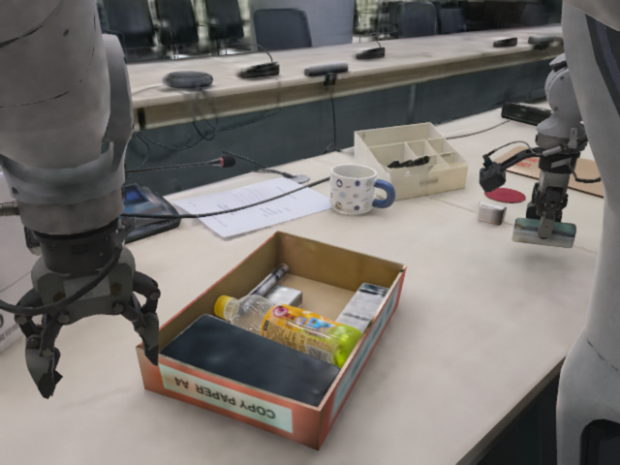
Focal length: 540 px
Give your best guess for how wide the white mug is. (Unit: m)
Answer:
0.134
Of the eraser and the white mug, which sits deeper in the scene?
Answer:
white mug
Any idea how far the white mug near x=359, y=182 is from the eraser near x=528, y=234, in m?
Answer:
0.336
